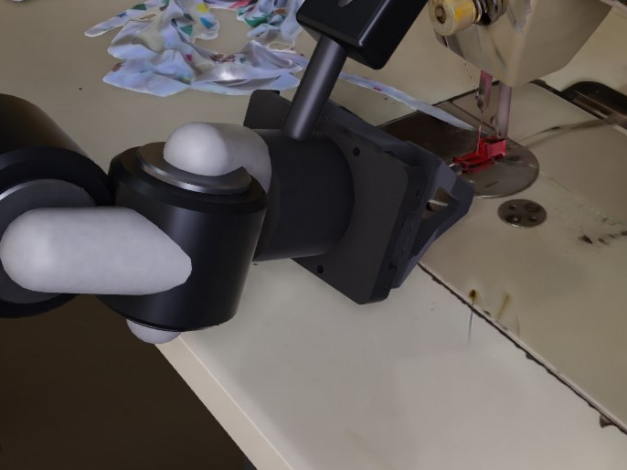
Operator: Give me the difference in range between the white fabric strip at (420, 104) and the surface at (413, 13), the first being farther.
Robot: Close to 0.211 m.
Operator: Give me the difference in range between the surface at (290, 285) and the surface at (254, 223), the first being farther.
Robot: Close to 0.141 m.
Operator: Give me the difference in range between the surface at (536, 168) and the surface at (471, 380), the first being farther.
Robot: Close to 0.131 m.
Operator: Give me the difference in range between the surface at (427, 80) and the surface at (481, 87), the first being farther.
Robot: Close to 0.111 m.
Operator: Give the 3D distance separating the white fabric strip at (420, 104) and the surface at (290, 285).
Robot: About 0.189 m, straight-line.
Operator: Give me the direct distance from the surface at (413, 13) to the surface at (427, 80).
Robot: Approximately 0.241 m.
